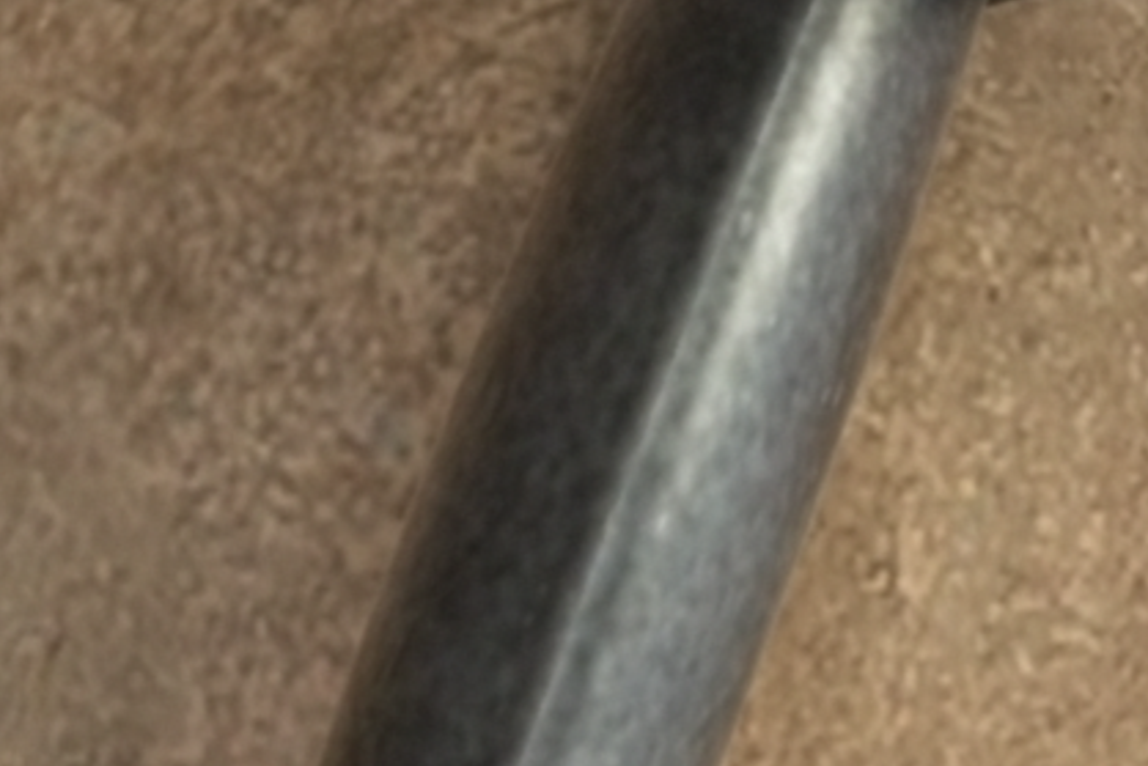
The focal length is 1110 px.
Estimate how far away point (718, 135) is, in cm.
14.2
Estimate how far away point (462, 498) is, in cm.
14.4
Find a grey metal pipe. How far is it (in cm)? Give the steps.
Location: (795, 78)
Endpoints: (436, 441), (793, 575)
Size in pixels = sqrt((793 - 436)**2 + (575 - 441)**2) = 381 px
Physical size ~ 5.3 cm
Depth = focal length * physical size / size in pixels = 1110 * 5.3 / 381 = 15.4 cm
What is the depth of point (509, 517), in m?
0.14
